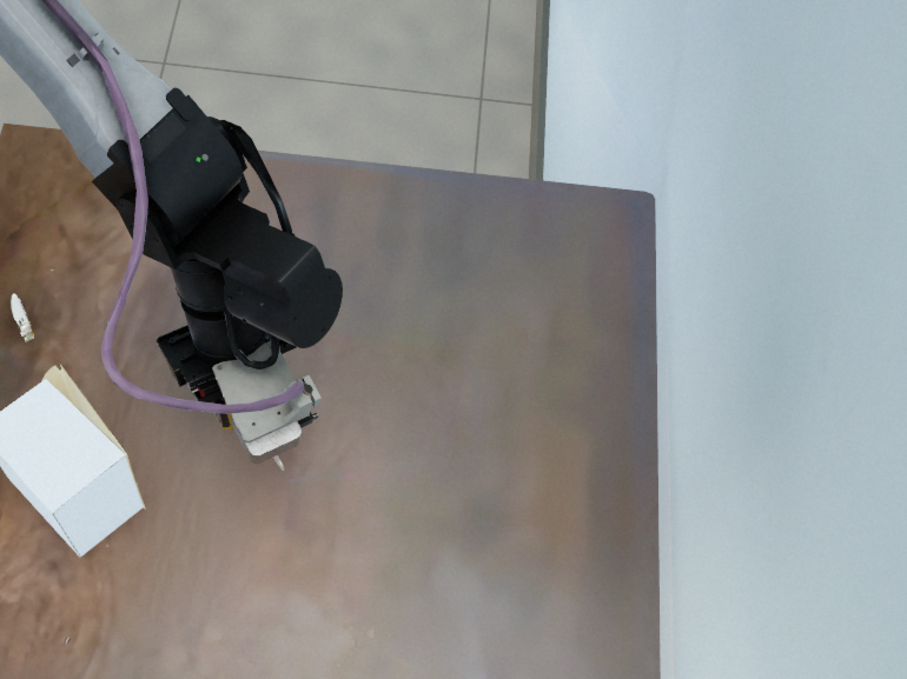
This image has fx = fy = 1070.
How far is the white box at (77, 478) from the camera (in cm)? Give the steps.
Real span ≈ 12.9 cm
Edge pixels: (18, 399), (115, 529)
Apparent span = √((115 - 18)² + (529 - 399)²) = 162 px
Distance = focal length · real span / apparent span = 1070 · 12.9 / 162 = 85.2 cm
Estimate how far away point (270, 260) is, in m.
0.685
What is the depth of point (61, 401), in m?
0.792
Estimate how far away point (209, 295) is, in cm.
74.8
